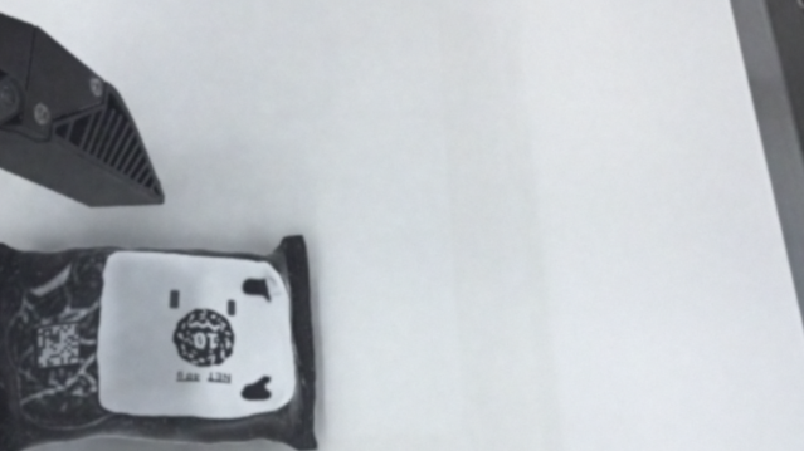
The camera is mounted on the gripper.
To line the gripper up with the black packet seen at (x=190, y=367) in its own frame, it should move 1.4 cm to the right and 1.1 cm down.
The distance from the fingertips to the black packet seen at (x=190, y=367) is 2.1 cm.
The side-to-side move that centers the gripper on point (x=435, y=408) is 10.2 cm to the right.
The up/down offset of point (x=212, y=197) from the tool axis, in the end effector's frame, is 6.1 cm up.
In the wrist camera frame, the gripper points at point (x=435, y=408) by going down.
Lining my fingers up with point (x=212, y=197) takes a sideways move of 0.4 cm to the right.
